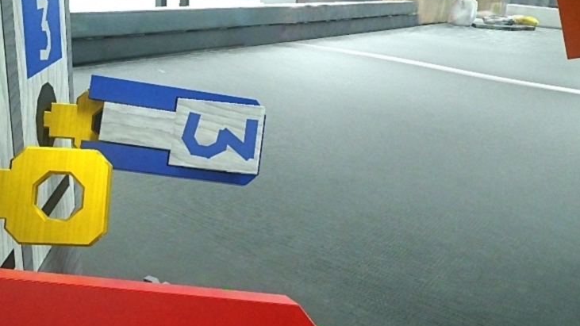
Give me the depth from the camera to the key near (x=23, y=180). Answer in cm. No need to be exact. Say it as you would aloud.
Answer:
Fifteen centimetres
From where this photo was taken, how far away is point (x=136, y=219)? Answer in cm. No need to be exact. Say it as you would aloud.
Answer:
Forty-one centimetres
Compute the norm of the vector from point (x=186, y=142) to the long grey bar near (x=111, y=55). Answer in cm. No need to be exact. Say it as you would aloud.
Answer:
Eighty centimetres
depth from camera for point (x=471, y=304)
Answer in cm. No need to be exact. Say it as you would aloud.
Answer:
Thirty-four centimetres
